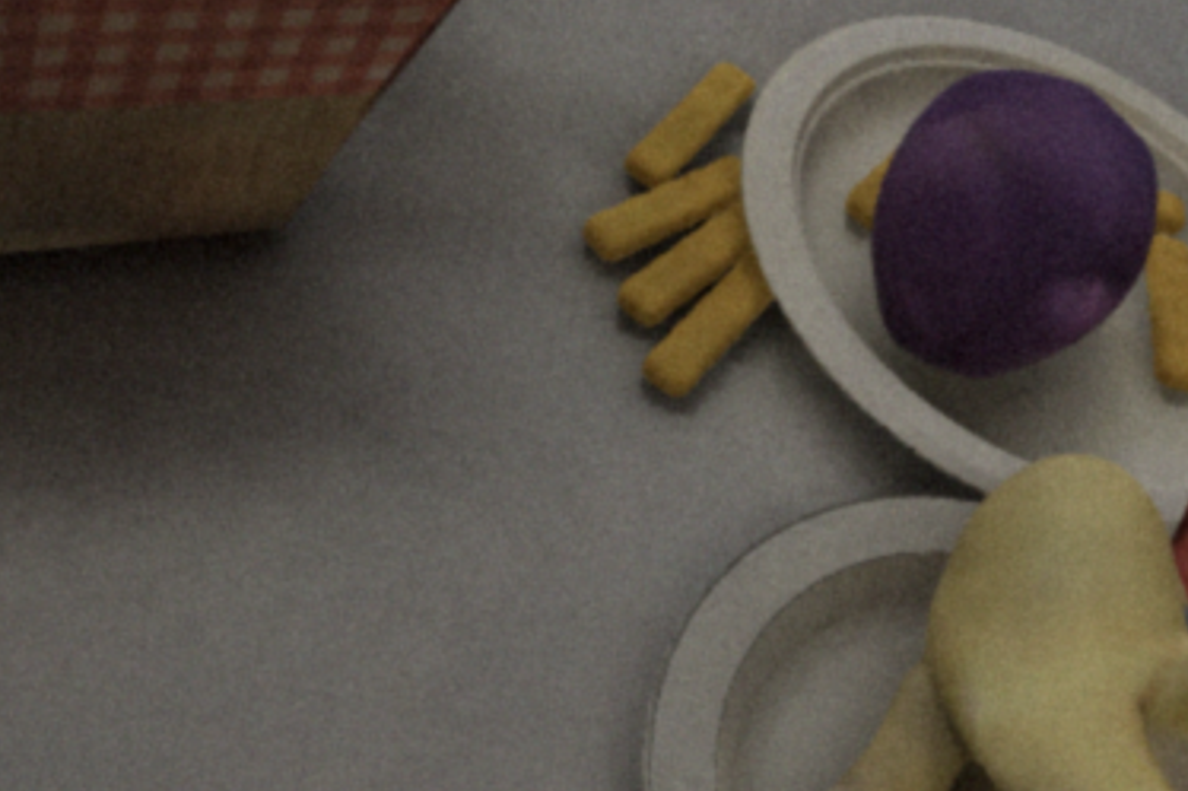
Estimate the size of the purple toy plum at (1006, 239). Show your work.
Real span ≈ 8.1 cm
Edges: (962, 374), (1061, 76)
Span in the image = √((1061 - 962)² + (374 - 76)²) = 314 px
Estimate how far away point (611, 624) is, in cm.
36.7
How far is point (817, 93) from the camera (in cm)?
46.4
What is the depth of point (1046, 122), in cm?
41.3
